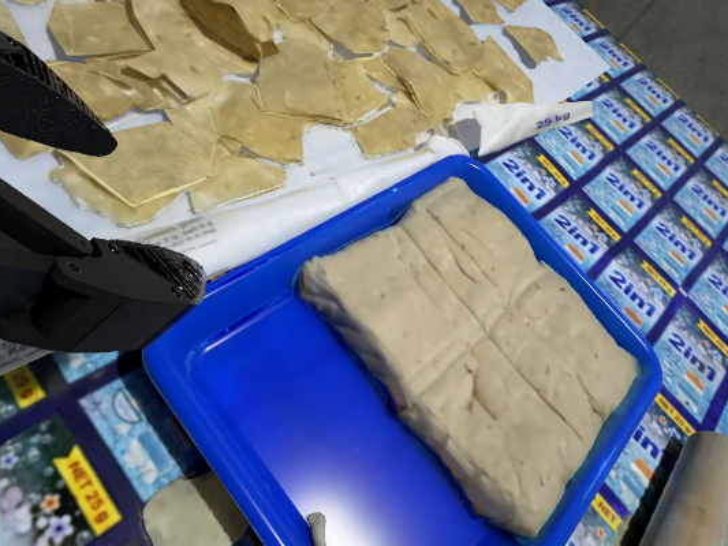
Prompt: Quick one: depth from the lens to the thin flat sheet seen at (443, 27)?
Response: That's 0.577 meters.

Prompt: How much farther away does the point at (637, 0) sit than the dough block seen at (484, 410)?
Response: Just about 0.712 meters.

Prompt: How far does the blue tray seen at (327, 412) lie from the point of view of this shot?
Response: It's about 0.315 meters away.

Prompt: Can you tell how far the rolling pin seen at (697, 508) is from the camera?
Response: It's 0.350 meters away.

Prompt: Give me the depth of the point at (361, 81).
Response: 0.480 meters, roughly.

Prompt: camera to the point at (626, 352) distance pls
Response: Roughly 0.416 meters.

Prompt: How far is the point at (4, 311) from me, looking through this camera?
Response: Roughly 0.124 meters from the viewpoint.

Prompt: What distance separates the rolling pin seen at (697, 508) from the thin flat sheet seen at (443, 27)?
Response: It's about 0.513 meters.

